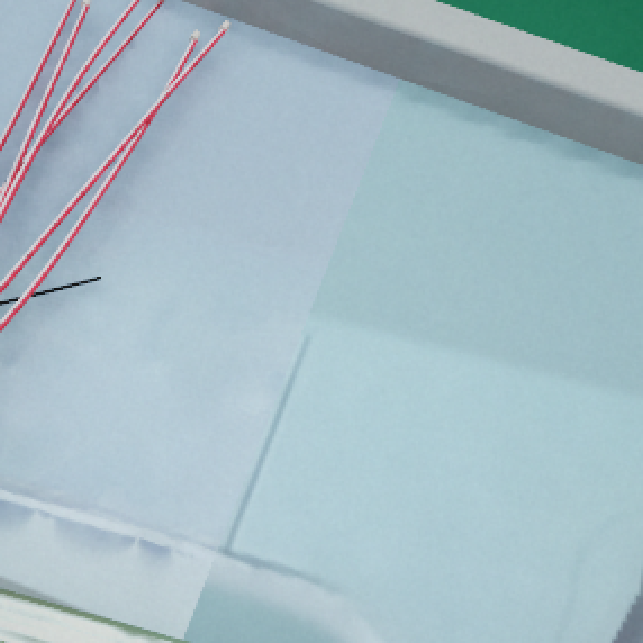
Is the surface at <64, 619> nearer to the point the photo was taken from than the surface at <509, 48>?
Yes
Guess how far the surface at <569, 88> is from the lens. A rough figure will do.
22 centimetres or so.
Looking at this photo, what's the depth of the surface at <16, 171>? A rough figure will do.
Its depth is about 15 centimetres.
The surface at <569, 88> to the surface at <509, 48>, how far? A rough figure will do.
Close to 2 centimetres.
